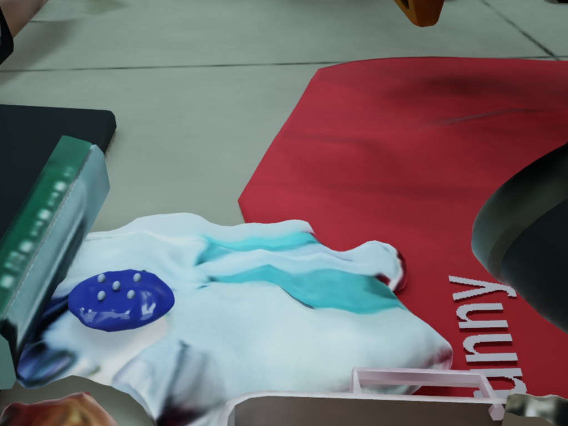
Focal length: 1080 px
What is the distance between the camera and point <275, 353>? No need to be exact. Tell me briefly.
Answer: Looks like 30 centimeters.
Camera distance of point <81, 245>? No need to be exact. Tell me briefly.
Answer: Estimated at 35 centimeters.
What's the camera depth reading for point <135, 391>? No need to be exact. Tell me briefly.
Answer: Looks like 28 centimeters.
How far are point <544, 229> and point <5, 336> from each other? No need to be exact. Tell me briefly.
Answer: Around 15 centimeters, point to point.
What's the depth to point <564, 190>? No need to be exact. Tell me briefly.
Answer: Roughly 19 centimeters.
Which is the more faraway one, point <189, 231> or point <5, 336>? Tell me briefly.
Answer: point <189, 231>
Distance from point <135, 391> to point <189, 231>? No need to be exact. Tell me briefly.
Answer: It's about 10 centimeters.
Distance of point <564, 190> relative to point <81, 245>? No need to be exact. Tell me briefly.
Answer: I'd say 20 centimeters.
